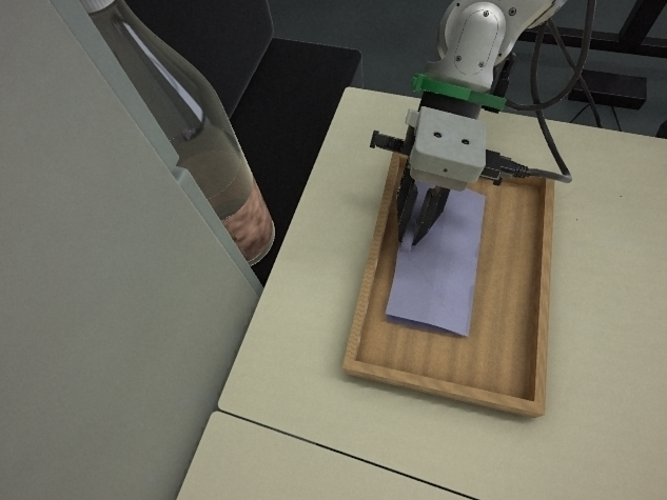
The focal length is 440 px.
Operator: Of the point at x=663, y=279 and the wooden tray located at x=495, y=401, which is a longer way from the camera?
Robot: That's the point at x=663, y=279.
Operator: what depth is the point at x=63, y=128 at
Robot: 18.1 cm or so.
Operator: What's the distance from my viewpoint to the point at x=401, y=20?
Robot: About 172.3 cm from the camera.
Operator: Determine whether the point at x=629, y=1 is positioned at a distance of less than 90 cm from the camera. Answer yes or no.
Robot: no
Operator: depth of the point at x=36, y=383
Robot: It's about 19.9 cm away.
